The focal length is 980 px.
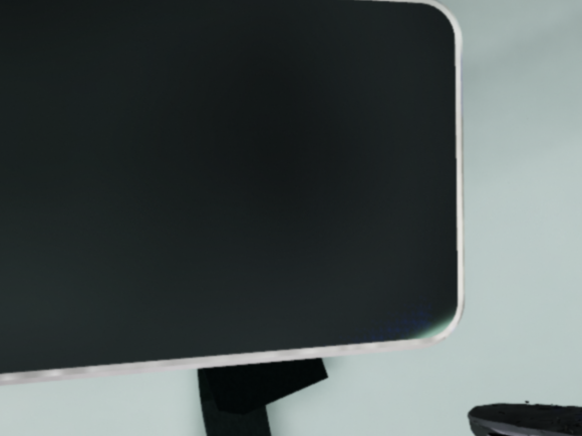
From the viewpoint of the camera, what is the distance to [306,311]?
7.81 inches

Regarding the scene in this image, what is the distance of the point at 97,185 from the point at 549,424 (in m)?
0.093

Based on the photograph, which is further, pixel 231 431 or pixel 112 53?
pixel 231 431

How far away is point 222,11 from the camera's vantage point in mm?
191

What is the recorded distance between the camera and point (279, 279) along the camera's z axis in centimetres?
19.6

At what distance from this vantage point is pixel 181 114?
0.620 feet

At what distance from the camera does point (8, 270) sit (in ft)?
0.590

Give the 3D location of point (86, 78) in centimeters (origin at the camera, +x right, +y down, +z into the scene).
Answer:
(-3.8, -2.6, 18.3)

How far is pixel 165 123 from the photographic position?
0.188 m

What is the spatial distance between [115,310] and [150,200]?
0.85 inches

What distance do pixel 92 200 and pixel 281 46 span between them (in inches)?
1.89

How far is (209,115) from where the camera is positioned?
0.191 metres

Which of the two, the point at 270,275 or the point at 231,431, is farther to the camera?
the point at 231,431

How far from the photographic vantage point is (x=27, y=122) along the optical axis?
0.180 m

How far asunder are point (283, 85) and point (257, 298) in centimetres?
4.3

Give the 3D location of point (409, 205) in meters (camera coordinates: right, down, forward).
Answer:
(0.025, -0.003, 0.205)

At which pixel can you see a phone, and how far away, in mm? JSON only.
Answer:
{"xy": [302, 226], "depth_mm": 198}
